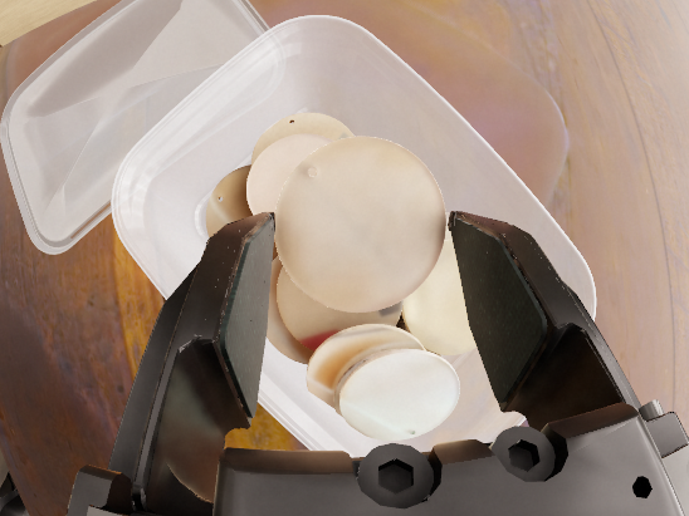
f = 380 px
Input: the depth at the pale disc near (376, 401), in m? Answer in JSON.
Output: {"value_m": 0.142}
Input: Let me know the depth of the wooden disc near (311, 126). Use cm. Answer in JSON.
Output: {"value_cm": 16.5}
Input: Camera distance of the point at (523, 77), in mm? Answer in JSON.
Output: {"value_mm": 179}
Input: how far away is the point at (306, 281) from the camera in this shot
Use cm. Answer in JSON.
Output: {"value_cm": 10.4}
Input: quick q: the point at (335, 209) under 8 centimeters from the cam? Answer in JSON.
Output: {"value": false}
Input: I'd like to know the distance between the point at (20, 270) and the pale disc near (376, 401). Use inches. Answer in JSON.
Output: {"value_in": 8.3}
